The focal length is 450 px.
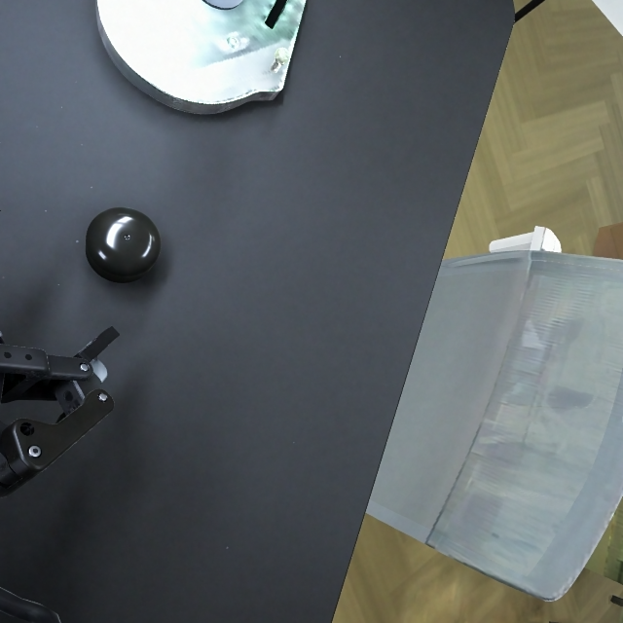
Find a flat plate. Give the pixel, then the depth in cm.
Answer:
(191, 67), 37.5 cm

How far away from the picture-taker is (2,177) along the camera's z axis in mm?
327

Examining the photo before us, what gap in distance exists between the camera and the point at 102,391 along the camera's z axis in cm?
23.1

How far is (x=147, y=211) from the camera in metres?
0.371

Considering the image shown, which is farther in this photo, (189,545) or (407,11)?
(407,11)

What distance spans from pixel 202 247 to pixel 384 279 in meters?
0.193

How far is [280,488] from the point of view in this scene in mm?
407

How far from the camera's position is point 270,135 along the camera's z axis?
0.426 metres

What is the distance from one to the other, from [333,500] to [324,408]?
8.9 centimetres

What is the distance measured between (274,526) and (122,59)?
1.351 ft

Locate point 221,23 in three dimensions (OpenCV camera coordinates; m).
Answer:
(-0.079, -0.251, 0.390)

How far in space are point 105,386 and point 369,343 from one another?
0.817 ft

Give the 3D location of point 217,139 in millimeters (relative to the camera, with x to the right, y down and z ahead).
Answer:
(-85, -155, 403)

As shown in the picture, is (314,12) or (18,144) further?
(314,12)

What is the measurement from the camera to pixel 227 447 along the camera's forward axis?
1.273ft

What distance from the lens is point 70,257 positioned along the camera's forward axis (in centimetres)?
34.4

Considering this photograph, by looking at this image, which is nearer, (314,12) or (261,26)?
(261,26)

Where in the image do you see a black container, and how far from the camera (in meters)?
(132, 234), 0.315 meters

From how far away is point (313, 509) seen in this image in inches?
16.56
